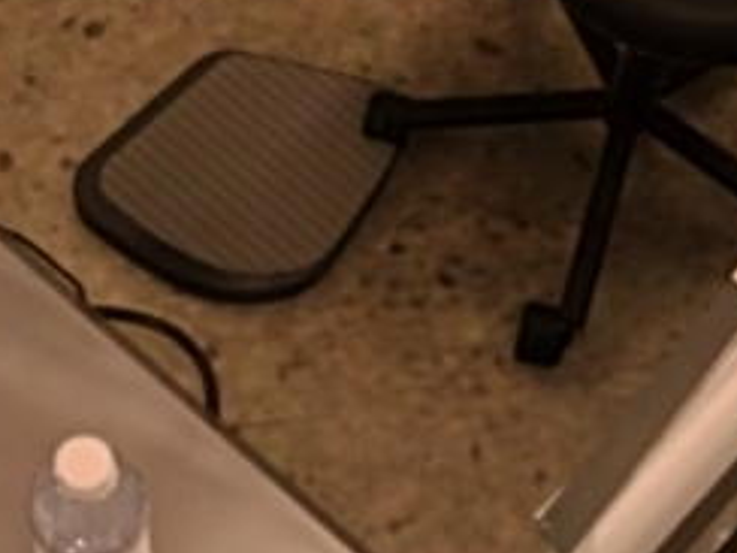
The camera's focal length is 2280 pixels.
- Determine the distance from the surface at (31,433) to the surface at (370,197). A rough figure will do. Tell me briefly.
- It comes to 1.0 meters.
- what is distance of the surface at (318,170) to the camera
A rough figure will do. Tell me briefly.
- 2.4 meters or so.
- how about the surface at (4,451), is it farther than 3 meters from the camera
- No.
